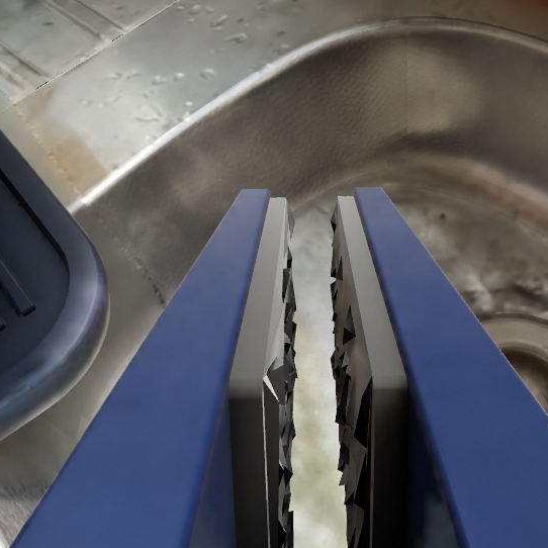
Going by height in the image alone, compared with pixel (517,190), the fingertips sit lower.
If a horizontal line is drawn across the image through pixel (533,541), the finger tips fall above it.
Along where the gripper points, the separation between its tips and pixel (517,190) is 33.1 cm.
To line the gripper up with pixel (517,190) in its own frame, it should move 12.6 cm to the right and 5.7 cm down.
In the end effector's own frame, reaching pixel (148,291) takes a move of 8.8 cm to the left, 10.1 cm down and 27.6 cm forward.
